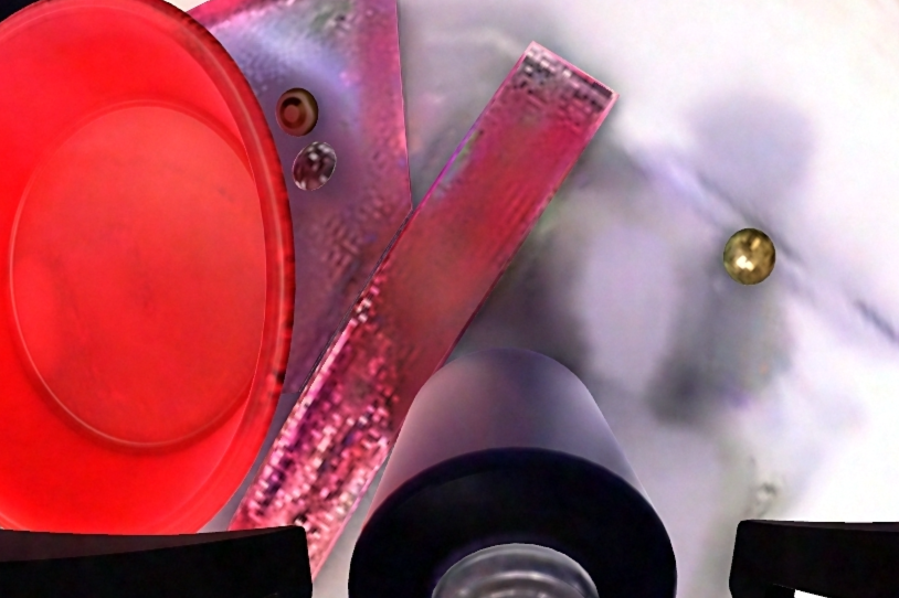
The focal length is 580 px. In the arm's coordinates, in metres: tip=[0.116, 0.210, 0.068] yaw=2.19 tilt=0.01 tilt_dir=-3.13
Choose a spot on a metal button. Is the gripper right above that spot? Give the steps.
Metal button: at (740, 257)
Going straight down, the gripper lands at: (509, 440)
Error right in the picture ≈ 0.068 m
Error up in the picture ≈ 0.054 m
Picture right, in the arm's axes = (cos(yaw), sin(yaw)) = (cos(2.19), sin(2.19)) = (-0.580, 0.814)
Picture up, in the arm's axes = (-sin(yaw), cos(yaw)) = (-0.814, -0.580)
Move = error right × picture right + error up × picture up = 0.068 × (-0.580, 0.814) + 0.054 × (-0.814, -0.580) = (-0.083, 0.024) m
New position = tip + move = (0.116, 0.210) + (-0.083, 0.024) = (0.033, 0.234) m
Distance to move = √((-0.083)² + 0.024²) = 0.086 m
Lined up (within 0.02 m)? 0.086 ≥ 0.02, so no
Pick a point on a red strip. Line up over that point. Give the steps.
Red strip: at (477, 222)
Going straight down, the gripper lands at: (509, 440)
Error right in the picture ≈ -0.009 m
Error up in the picture ≈ 0.064 m
Picture right, in the arm's axes = (cos(yaw), sin(yaw)) = (cos(2.19), sin(2.19)) = (-0.580, 0.814)
Picture up, in the arm's axes = (-sin(yaw), cos(yaw)) = (-0.814, -0.580)
Move = error right × picture right + error up × picture up = -0.009 × (-0.580, 0.814) + 0.064 × (-0.814, -0.580) = (-0.047, -0.044) m
New position = tip + move = (0.116, 0.210) + (-0.047, -0.044) = (0.069, 0.166) m
Distance to move = √((-0.047)² + (-0.044)²) = 0.064 m
Lined up to begin with (within 0.02 m)? 0.064 ≥ 0.02, so no
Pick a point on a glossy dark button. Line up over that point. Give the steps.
Glossy dark button: at (323, 159)
Going straight down, the gripper lands at: (509, 440)
Error right in the picture ≈ -0.053 m
Error up in the picture ≈ 0.082 m
Picture right, in the arm's axes = (cos(yaw), sin(yaw)) = (cos(2.19), sin(2.19)) = (-0.580, 0.814)
Picture up, in the arm's axes = (-sin(yaw), cos(yaw)) = (-0.814, -0.580)
Move = error right × picture right + error up × picture up = -0.053 × (-0.580, 0.814) + 0.082 × (-0.814, -0.580) = (-0.036, -0.091) m
New position = tip + move = (0.116, 0.210) + (-0.036, -0.091) = (0.080, 0.119) m
Distance to move = √((-0.036)² + (-0.091)²) = 0.098 m
Lined up to begin with (within 0.02 m)? 0.098 ≥ 0.02, so no
